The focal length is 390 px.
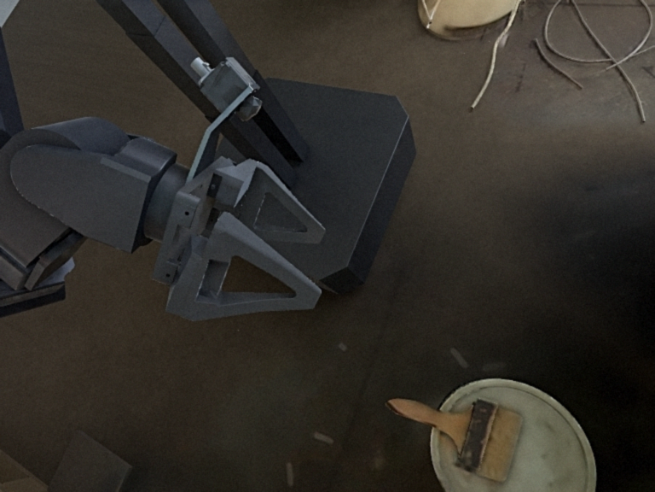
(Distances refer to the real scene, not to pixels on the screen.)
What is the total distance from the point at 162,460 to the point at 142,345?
0.410 metres

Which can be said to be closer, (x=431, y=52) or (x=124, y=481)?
(x=124, y=481)

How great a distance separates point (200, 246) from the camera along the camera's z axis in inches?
8.86

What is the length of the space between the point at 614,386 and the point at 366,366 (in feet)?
2.117

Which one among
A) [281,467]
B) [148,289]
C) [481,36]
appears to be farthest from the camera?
[148,289]

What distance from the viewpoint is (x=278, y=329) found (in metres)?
1.341

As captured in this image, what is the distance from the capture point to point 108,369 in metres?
1.510

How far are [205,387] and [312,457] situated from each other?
44.0 centimetres

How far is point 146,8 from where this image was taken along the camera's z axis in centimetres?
65.3

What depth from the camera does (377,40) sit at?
159.0 cm

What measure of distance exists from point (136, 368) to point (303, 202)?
91.4 cm

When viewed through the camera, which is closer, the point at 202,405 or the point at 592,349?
the point at 592,349

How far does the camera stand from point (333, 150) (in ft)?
3.955

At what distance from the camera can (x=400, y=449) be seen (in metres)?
1.112

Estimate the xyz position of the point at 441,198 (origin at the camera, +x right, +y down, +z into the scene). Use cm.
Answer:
(37.5, -15.6, 130.1)

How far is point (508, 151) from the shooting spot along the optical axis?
4.192 feet

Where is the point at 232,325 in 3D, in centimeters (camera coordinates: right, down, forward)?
(-33.8, 28.0, 140.1)
